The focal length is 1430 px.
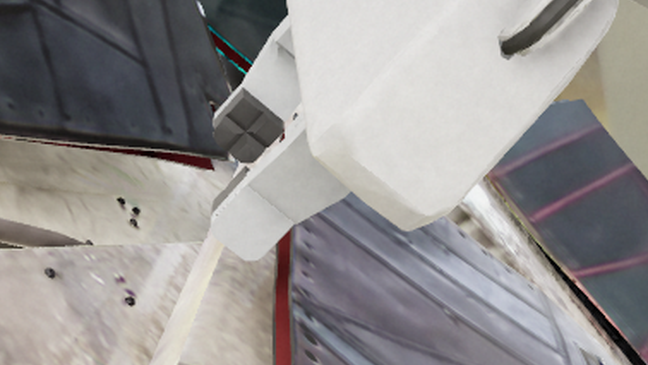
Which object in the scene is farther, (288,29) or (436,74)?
(288,29)

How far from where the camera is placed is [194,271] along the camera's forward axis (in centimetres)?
44.8

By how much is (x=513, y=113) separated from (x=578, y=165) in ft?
1.699

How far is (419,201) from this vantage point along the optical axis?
330 millimetres

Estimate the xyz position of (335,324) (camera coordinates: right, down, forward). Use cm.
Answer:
(0.3, 3.9, 39.2)

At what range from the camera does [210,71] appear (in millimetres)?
528

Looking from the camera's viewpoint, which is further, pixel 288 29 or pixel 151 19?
pixel 151 19

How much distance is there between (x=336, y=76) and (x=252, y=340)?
0.082 metres

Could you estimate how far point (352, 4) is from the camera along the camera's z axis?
38.1 cm

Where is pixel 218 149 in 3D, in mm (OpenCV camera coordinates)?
(-38, -12, 510)

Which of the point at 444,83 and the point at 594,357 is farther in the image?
the point at 594,357

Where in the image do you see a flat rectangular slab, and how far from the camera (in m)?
(30,333), 0.350 m

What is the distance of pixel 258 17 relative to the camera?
65.6 centimetres

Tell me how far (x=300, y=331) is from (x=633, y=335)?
16.96 inches

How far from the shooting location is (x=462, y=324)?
1.500 ft

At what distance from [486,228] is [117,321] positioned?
0.363 metres

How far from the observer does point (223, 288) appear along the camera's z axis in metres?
0.399

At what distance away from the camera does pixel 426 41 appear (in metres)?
0.319
